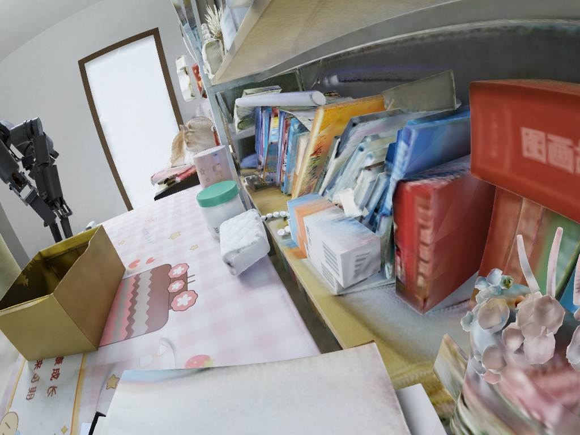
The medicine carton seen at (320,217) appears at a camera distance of 29.1 cm.
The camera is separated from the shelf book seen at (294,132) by 37.2 cm.
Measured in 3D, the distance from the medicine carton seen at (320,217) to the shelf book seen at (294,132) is 14.8 cm.
